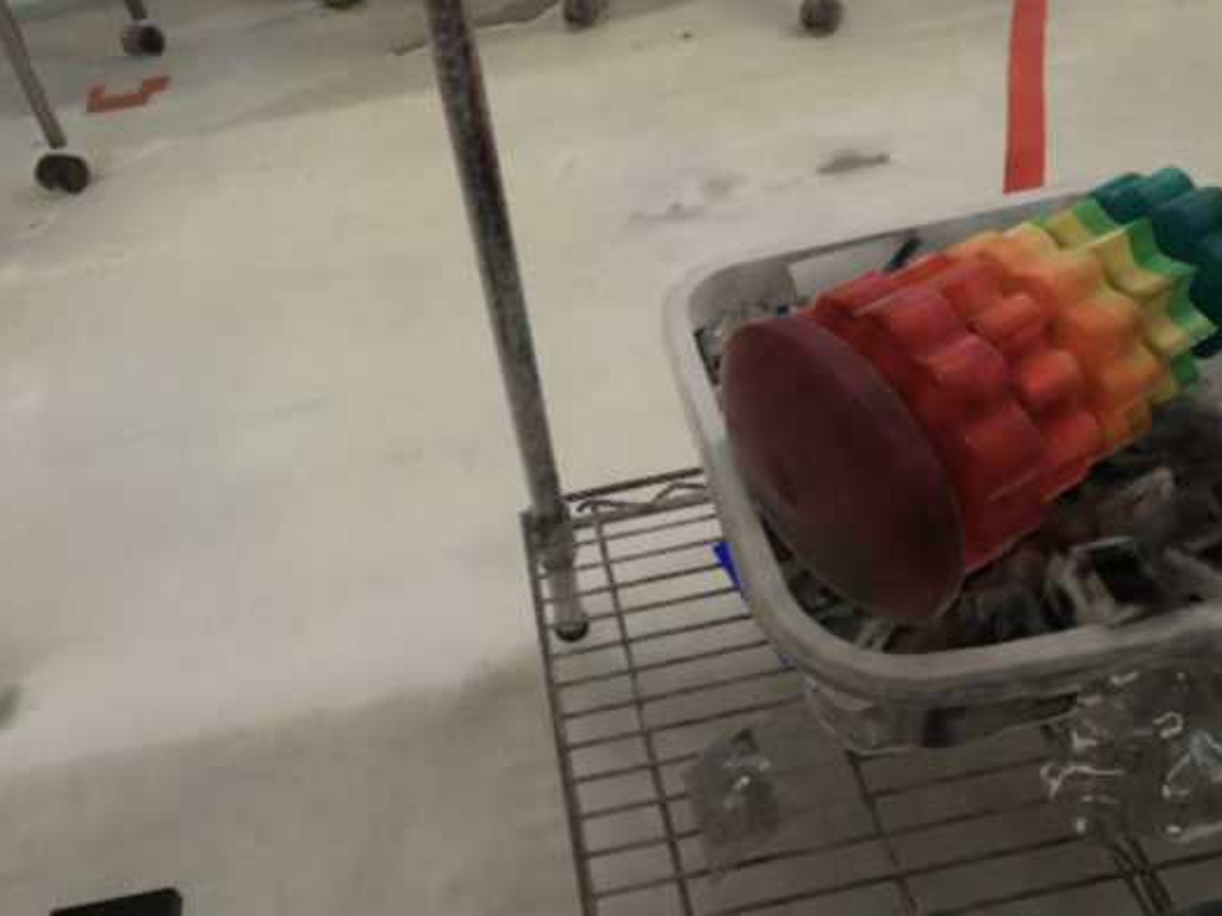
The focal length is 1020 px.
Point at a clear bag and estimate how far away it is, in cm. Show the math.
Pixel: (797, 753)
Opposite edges: (696, 822), (840, 744)
Size in pixels = √((840 - 696)² + (822 - 744)²) = 164 px
Real size ≈ 8.7 cm
Depth = focal length · real size / size in pixels = 1020 · 8.7 / 164 = 54.1 cm
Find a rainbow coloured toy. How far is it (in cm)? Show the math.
Pixel: (818, 445)
Opposite edges: (744, 325), (936, 614)
Size in pixels = √((936 - 744)² + (614 - 325)²) = 347 px
Real size ≈ 14.7 cm
Depth = focal length · real size / size in pixels = 1020 · 14.7 / 347 = 43.2 cm
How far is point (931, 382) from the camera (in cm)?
41.6
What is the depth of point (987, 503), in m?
0.423
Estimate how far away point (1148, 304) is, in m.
0.457
